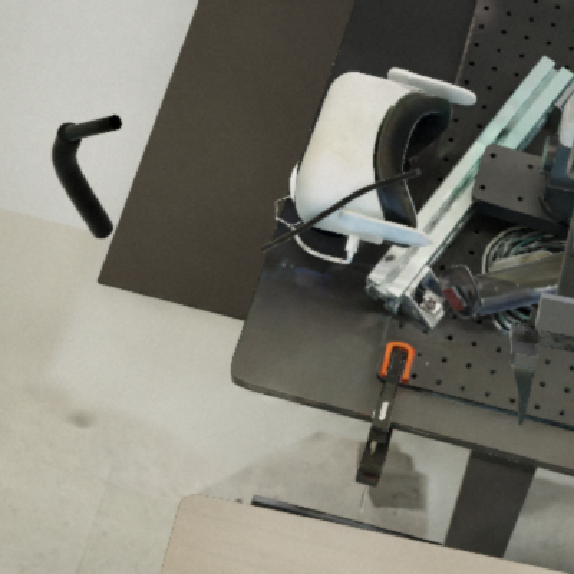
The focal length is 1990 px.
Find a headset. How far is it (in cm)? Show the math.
Pixel: (333, 162)
Endpoints: (294, 207), (420, 75)
Size in the image = √((420 − 294)² + (207 − 75)²) = 182 px
Actual size ≈ 19.1 cm
Depth = focal length × actual size ÷ size in the image = 1990 × 19.1 ÷ 182 = 208.8 cm
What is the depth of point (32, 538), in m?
2.617
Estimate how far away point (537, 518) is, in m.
2.714
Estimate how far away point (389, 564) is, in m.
1.906
